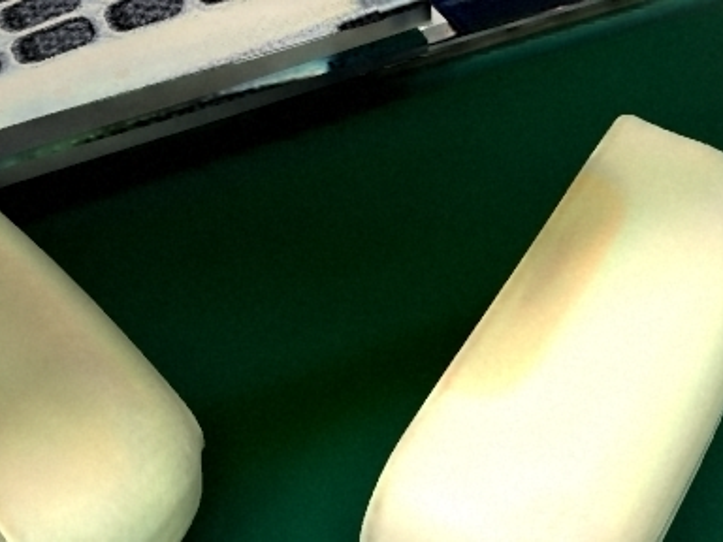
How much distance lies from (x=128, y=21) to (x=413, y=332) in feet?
0.36

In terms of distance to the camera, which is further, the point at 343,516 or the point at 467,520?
the point at 343,516

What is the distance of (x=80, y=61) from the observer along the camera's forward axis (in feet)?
0.90

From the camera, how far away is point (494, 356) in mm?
185

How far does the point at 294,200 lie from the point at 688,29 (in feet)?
0.39

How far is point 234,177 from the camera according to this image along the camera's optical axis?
0.901 feet

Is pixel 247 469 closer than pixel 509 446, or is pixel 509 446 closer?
pixel 509 446

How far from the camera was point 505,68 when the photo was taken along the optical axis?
0.980 ft

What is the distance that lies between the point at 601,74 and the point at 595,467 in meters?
0.15

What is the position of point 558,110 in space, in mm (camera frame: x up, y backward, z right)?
(39, -285, 48)

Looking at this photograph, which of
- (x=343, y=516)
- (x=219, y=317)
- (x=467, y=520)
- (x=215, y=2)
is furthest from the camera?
(x=215, y=2)

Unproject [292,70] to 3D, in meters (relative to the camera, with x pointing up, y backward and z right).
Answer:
(0.048, -0.280, -0.016)

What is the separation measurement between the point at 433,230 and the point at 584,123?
0.05m

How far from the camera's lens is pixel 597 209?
20.9 cm

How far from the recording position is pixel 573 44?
304mm

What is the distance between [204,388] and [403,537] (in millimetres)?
72

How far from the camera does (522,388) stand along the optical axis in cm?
18.1

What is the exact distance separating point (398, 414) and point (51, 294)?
0.222 feet

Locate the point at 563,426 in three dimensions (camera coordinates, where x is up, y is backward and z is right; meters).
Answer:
(-0.023, -0.176, 0.030)

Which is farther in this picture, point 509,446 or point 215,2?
point 215,2

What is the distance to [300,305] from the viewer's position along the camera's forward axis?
0.24 m

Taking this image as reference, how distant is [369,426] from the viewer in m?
0.22

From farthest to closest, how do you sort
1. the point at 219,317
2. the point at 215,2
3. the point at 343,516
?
the point at 215,2 > the point at 219,317 > the point at 343,516
